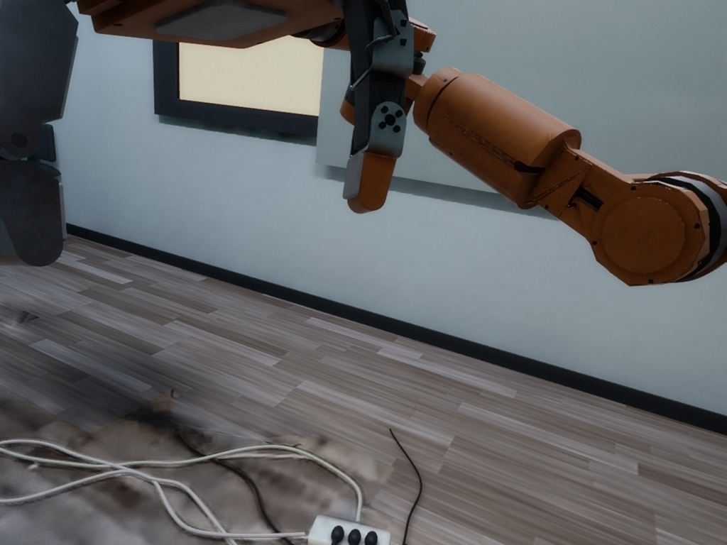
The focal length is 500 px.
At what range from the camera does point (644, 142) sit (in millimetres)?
1794

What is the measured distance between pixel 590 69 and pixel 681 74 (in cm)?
29.1

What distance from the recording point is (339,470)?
1.494 m

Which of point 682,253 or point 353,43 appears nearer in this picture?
point 353,43

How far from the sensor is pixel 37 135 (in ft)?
0.554

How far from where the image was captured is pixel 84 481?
4.442ft

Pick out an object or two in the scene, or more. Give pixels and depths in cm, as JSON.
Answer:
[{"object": "white electrical cable", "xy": [222, 533], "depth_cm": 123.3}]

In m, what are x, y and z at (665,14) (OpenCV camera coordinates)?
(1.019, -0.870, 1.681)

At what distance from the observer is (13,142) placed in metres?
0.163

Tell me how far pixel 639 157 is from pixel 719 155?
241 millimetres

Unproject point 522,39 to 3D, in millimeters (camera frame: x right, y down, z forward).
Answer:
(603, -887, 1895)

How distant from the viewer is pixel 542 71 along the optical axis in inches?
74.35

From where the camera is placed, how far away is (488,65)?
6.468 feet

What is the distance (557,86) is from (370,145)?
6.160 feet

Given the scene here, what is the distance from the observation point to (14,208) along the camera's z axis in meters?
0.164

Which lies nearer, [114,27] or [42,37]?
[42,37]

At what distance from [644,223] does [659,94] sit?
173.7 cm
